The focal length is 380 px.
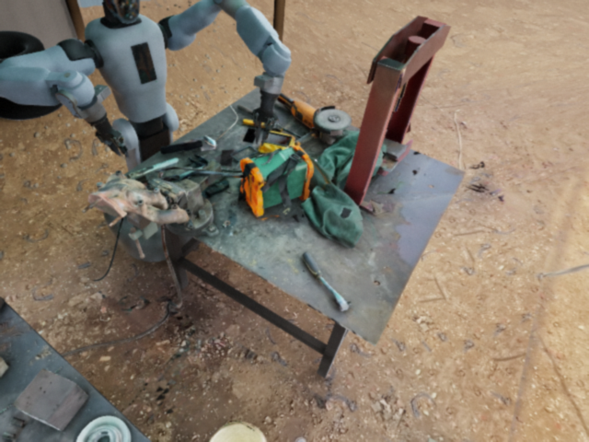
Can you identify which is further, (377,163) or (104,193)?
(377,163)

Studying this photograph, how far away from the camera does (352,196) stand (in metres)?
1.567

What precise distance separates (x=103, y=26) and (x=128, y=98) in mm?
267

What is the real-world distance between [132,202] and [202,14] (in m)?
0.821

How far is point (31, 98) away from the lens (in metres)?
1.163

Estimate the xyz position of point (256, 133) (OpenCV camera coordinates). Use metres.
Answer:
(-0.140, -0.320, 1.404)

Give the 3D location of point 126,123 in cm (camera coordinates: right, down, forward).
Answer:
(-73.7, -42.6, 167.5)

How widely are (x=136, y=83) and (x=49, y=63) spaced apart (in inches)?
11.61

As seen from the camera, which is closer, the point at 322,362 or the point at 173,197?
the point at 173,197

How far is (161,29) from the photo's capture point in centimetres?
153.9

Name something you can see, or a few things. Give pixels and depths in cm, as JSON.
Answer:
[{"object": "orange angle grinder", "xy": [320, 118], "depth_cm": 181.1}, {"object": "ratchet", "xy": [309, 259], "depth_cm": 136.0}, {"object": "rusty exhaust manifold", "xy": [124, 195], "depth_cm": 111.8}, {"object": "small block", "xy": [42, 401], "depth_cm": 89.7}]

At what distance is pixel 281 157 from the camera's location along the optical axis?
1456mm

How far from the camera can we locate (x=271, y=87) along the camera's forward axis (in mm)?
1288

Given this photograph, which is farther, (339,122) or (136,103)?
(339,122)

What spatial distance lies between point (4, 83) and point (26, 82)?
7.1 centimetres

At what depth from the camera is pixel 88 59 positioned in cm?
138.7

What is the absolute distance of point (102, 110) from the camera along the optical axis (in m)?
1.227

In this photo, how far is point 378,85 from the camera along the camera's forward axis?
47.77 inches
